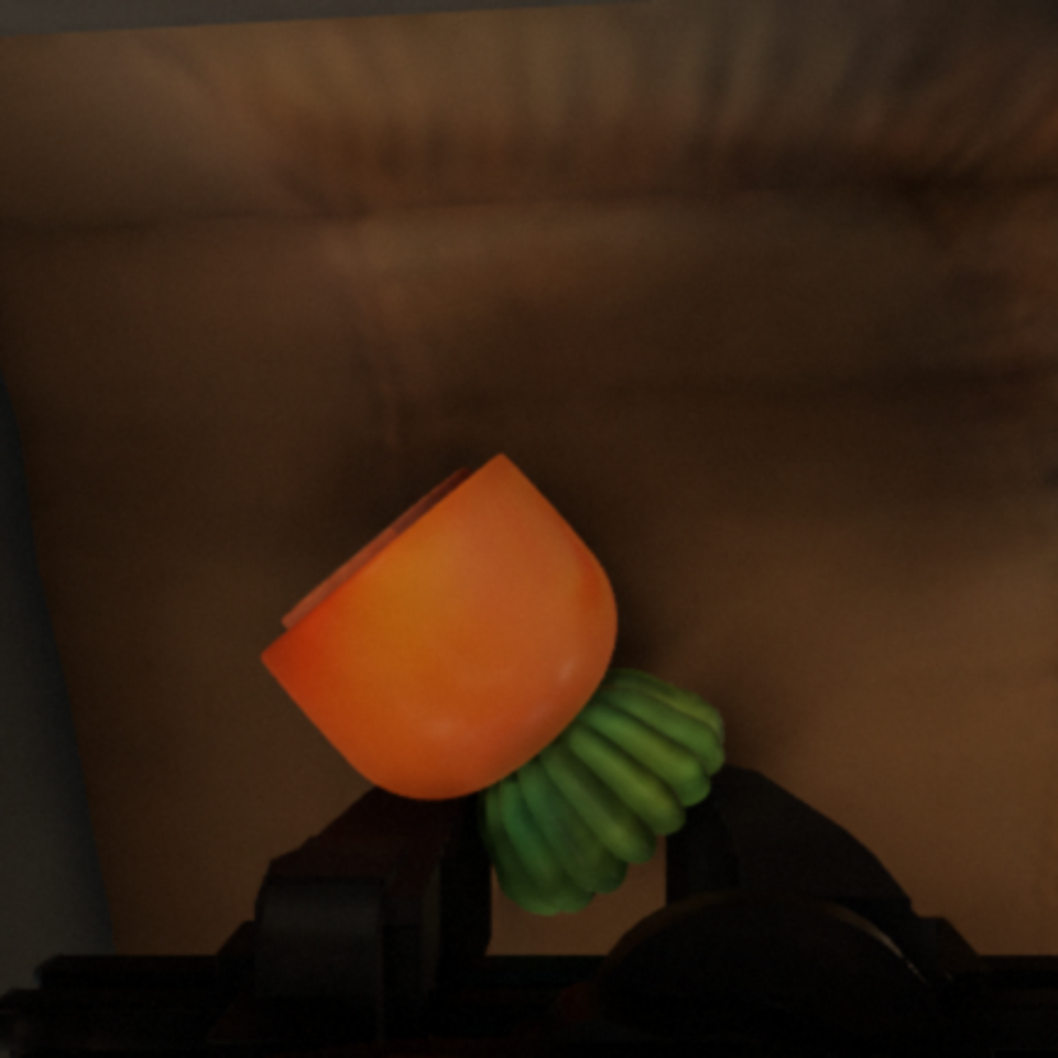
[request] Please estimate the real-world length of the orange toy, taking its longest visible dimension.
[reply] ~43 mm
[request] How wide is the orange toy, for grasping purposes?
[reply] ~30 mm
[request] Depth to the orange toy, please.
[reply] ~91 mm
